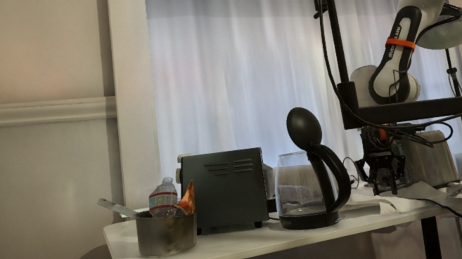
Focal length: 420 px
What's the actual width of the glass electric kettle at (299, 191) in centimetres? Answer in JSON.
Answer: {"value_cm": 17.4}
What size is the glass electric kettle at (299, 191) along its longest edge in centimetres? Answer in JSON.
Answer: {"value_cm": 27.3}
